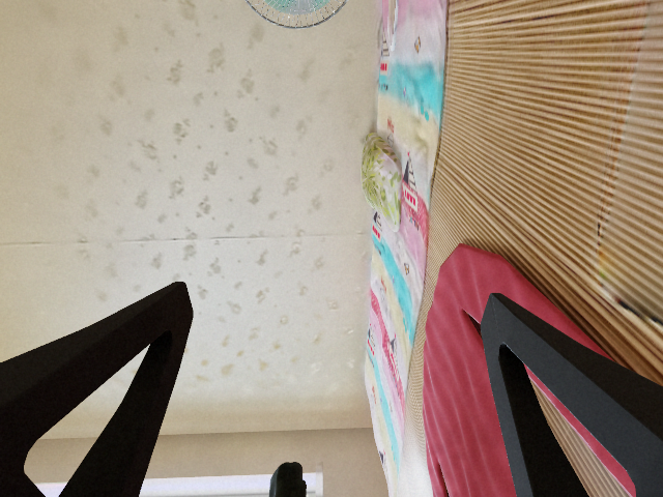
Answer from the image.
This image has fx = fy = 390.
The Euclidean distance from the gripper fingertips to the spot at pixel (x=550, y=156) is thirty-nine centimetres.
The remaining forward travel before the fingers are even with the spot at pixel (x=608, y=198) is twenty-two centimetres.
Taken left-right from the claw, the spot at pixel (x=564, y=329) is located twenty-one centimetres to the right.
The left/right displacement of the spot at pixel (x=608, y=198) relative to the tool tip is twenty-three centimetres to the right.
